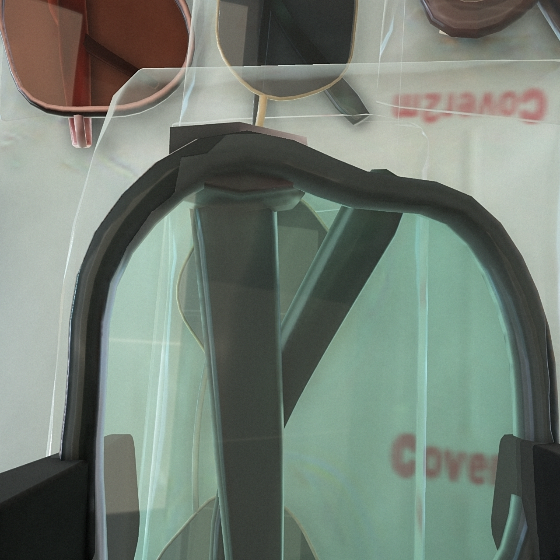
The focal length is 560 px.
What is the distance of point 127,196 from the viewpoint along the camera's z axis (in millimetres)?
56

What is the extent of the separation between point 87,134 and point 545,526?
15.6 cm

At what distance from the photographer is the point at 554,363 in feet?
0.204

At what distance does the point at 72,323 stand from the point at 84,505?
1.7 cm

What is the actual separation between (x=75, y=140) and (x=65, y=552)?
0.141 metres

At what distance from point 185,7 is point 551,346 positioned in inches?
5.85

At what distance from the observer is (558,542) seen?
0.054 metres

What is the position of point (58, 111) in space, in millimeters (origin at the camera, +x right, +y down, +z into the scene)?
(-61, -47, 154)

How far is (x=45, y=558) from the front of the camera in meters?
0.044

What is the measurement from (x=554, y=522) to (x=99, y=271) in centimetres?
5.1

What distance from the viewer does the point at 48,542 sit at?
45mm

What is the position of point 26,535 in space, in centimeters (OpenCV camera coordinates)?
(-1.9, 1.9, 4.1)

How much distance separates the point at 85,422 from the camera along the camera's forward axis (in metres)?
0.053

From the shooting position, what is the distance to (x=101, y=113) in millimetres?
157

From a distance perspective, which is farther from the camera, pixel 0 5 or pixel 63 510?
pixel 0 5

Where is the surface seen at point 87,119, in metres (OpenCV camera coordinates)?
(-0.059, -0.049, 0.170)

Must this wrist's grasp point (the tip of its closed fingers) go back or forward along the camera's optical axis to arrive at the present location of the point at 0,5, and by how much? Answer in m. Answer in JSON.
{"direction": "forward", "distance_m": 0.081}

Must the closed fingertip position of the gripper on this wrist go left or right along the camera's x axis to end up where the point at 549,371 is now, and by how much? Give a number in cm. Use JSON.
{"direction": "right", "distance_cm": 2.5}

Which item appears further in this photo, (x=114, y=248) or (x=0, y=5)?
(x=0, y=5)

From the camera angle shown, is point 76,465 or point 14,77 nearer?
point 76,465

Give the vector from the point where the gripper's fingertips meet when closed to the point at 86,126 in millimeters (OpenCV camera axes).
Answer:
(-63, -72, 98)

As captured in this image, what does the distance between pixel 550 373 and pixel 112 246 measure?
0.049 metres

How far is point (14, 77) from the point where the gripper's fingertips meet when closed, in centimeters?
13.8

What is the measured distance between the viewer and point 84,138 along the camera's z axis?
163 mm

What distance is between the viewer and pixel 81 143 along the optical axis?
16.4 cm
